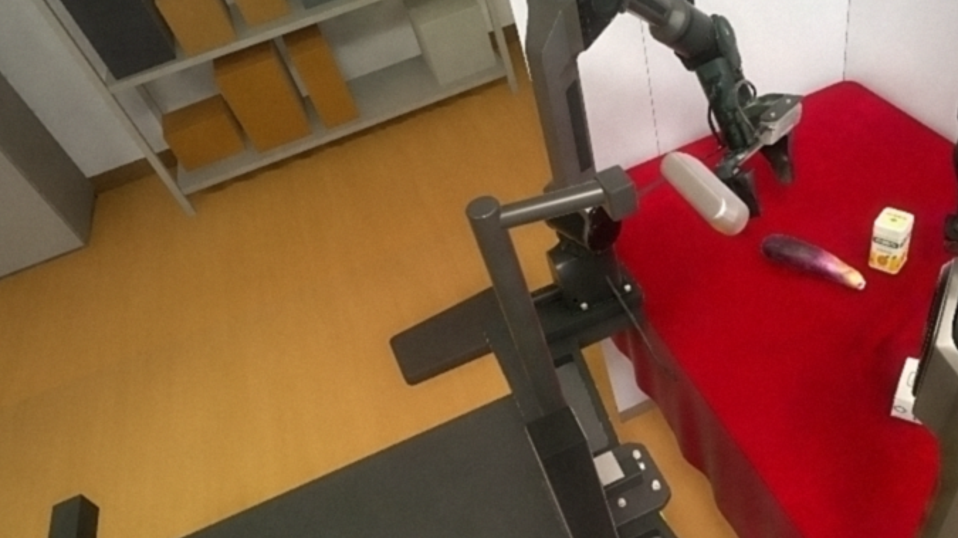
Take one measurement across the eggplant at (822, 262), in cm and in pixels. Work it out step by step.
Real size ≈ 14.8 cm
Edge pixels: (762, 242), (861, 275)
Size in pixels = √((861 - 762)² + (275 - 242)²) = 104 px
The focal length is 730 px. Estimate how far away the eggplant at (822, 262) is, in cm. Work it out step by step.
Distance = focal length × real size / size in pixels = 730 × 14.8 / 104 = 103.9 cm
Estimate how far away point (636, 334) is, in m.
1.179
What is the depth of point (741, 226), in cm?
51.1
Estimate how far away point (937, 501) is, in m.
0.414
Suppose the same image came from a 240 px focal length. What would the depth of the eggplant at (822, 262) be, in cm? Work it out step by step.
Distance = focal length × real size / size in pixels = 240 × 14.8 / 104 = 34.2 cm
